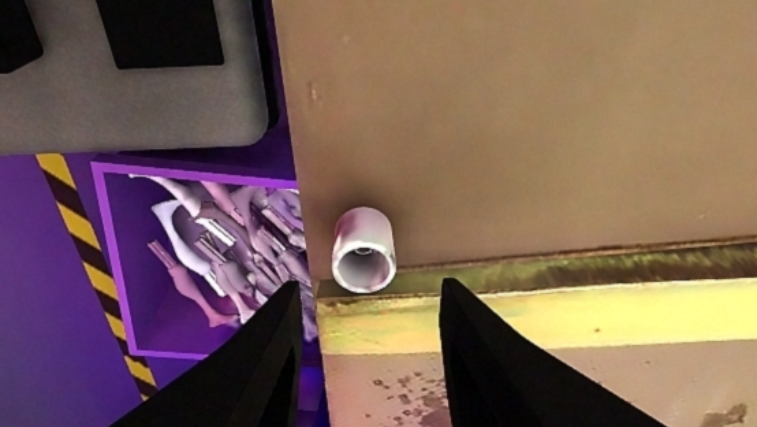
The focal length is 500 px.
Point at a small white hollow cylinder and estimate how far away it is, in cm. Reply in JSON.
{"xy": [357, 230], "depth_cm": 12.7}
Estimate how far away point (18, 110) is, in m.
0.724
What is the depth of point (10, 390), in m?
1.356
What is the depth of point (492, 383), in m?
0.076
